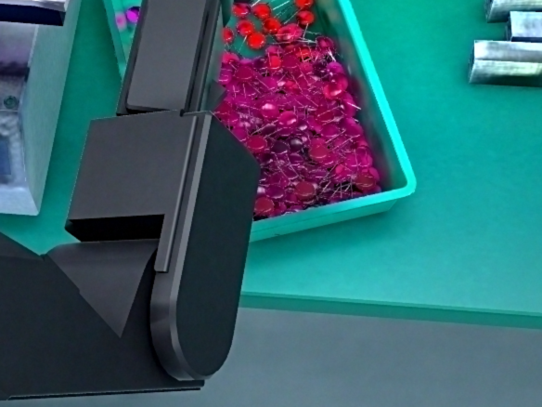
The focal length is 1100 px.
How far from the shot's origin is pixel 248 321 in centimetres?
177.9

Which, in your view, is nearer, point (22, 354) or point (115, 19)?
point (22, 354)

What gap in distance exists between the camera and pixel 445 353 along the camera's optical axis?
1.76 meters

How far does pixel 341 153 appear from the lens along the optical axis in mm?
1074

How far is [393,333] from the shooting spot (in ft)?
5.81

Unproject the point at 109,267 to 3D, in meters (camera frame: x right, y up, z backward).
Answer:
(-0.099, -0.039, -0.671)

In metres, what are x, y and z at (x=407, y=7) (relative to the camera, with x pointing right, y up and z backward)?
(0.144, 0.206, -1.169)

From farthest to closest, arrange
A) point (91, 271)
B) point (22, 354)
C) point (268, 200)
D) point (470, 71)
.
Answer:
point (470, 71) > point (268, 200) > point (91, 271) > point (22, 354)

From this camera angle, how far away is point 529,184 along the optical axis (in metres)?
1.07

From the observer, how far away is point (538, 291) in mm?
1021

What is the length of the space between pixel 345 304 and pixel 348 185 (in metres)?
0.12

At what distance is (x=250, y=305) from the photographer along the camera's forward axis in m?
1.04

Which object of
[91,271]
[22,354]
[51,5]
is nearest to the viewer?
[22,354]

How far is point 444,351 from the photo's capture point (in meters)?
1.76

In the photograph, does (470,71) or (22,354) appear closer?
(22,354)

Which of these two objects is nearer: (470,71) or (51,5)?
(51,5)

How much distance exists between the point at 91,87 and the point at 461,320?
0.43 metres

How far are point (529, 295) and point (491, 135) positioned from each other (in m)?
0.17

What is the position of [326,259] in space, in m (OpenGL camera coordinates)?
(0.051, -0.052, -1.034)

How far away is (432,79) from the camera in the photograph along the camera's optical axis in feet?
3.70

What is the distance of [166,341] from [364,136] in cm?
48.4

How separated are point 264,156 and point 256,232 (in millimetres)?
93

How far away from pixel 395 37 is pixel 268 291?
0.31 meters
